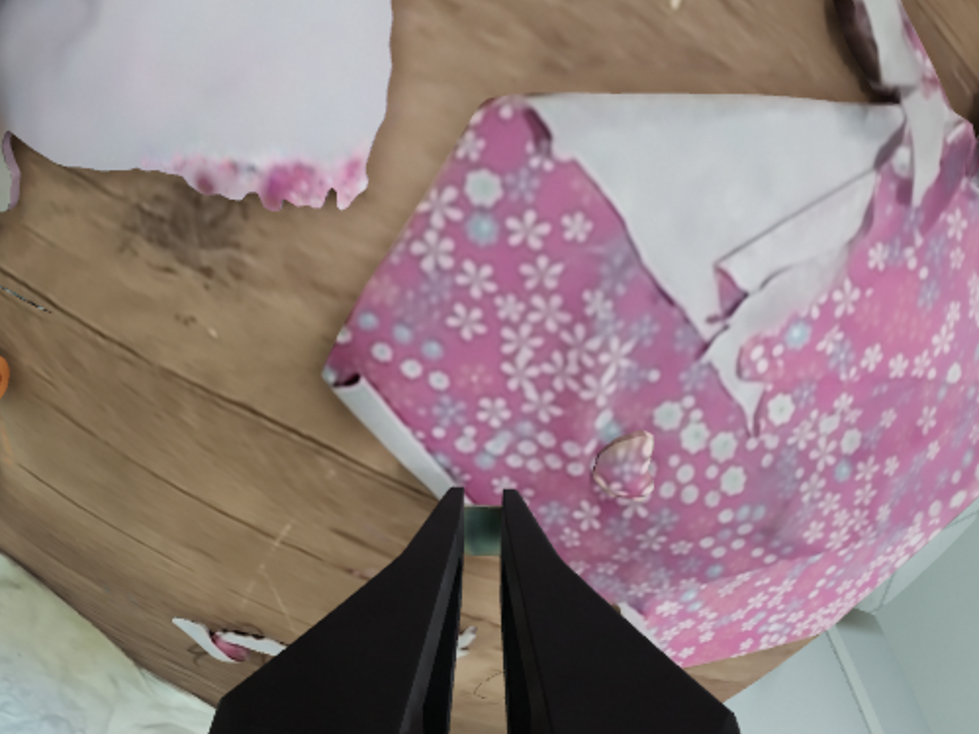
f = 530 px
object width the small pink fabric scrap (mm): 15
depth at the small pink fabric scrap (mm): 148
